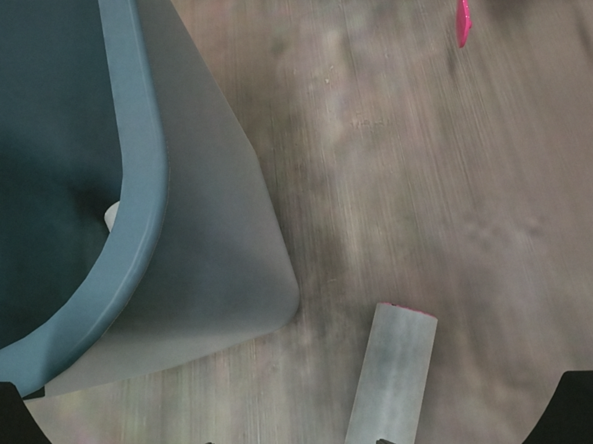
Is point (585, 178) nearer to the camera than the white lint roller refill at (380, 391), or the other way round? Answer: The white lint roller refill at (380, 391)
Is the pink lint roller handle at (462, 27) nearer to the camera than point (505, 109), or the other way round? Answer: The pink lint roller handle at (462, 27)
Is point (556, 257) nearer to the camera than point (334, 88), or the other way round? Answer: Point (556, 257)
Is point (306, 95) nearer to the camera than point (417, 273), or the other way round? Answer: Point (417, 273)
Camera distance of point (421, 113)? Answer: 33.4 cm
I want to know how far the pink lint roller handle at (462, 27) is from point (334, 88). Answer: 13.9 cm
